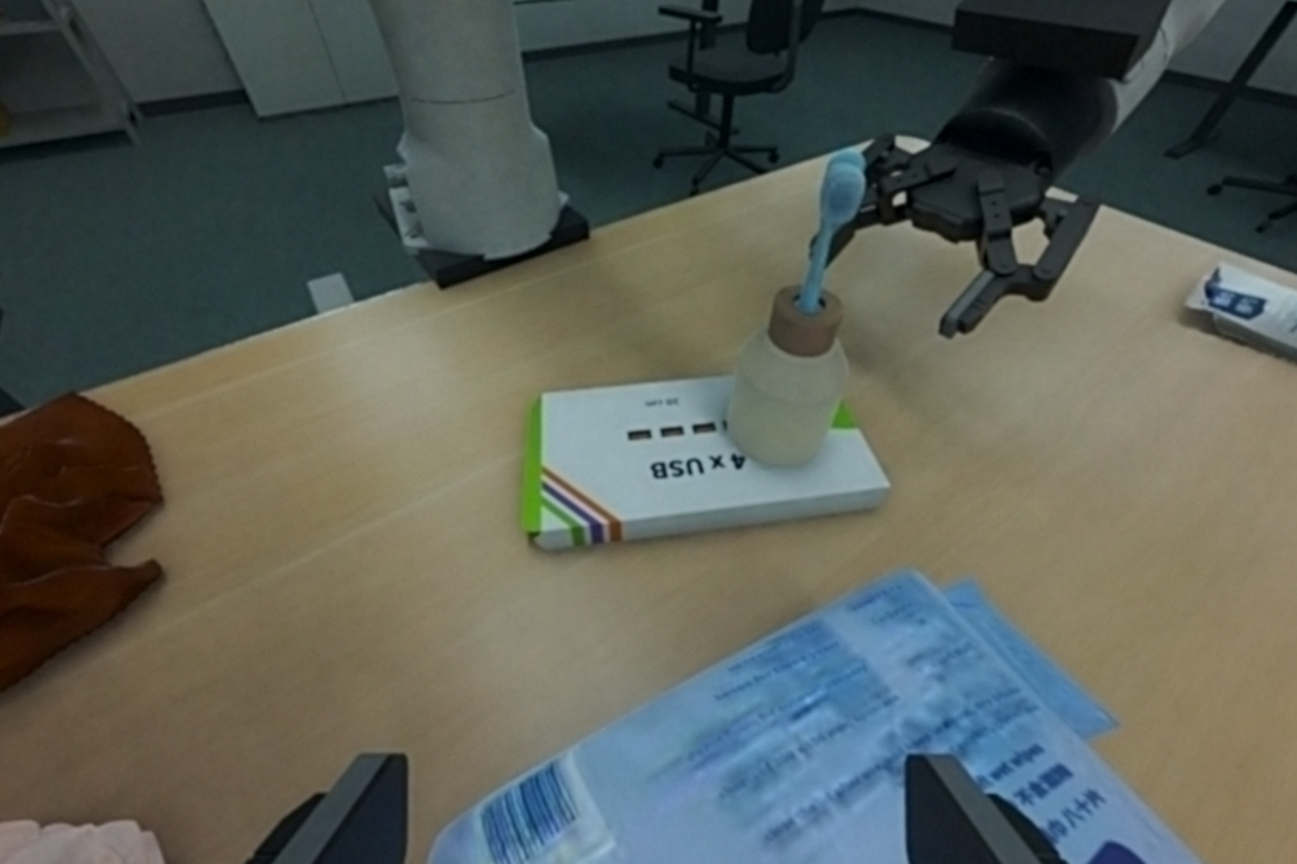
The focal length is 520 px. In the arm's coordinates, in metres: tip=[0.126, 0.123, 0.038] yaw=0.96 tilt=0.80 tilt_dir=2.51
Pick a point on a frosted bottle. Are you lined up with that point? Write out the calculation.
Frosted bottle: at (801, 411)
Spot straight below the gripper: (650, 827)
Gap right in the picture ≈ 0.083 m
Gap up in the picture ≈ 0.176 m
Picture right, in the arm's axes = (cos(yaw), sin(yaw)) = (cos(0.96), sin(0.96)) = (0.574, 0.819)
Picture up, in the arm's axes = (-sin(yaw), cos(yaw)) = (-0.819, 0.574)
Move = gap right * picture right + gap up * picture up = 0.083 * (0.574, 0.819) + 0.176 * (-0.819, 0.574) = (-0.097, 0.169) m
Target = tip + move = (0.126, 0.123) + (-0.097, 0.169) = (0.029, 0.292) m
Length of the move = sqrt((-0.097)^2 + 0.169^2) = 0.195 m
Lined up (within 0.02 m)? 0.195 >= 0.02, so no
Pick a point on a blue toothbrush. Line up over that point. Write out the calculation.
Blue toothbrush: at (838, 210)
Spot straight below the gripper: (650, 827)
Gap right in the picture ≈ 0.076 m
Gap up in the picture ≈ 0.185 m
Picture right, in the arm's axes = (cos(yaw), sin(yaw)) = (cos(0.96), sin(0.96)) = (0.574, 0.819)
Picture up, in the arm's axes = (-sin(yaw), cos(yaw)) = (-0.819, 0.574)
Move = gap right * picture right + gap up * picture up = 0.076 * (0.574, 0.819) + 0.185 * (-0.819, 0.574) = (-0.108, 0.168) m
Target = tip + move = (0.126, 0.123) + (-0.108, 0.168) = (0.018, 0.291) m
Length of the move = sqrt((-0.108)^2 + 0.168^2) = 0.200 m
Lined up to begin with (within 0.02 m)? 0.200 >= 0.02, so no
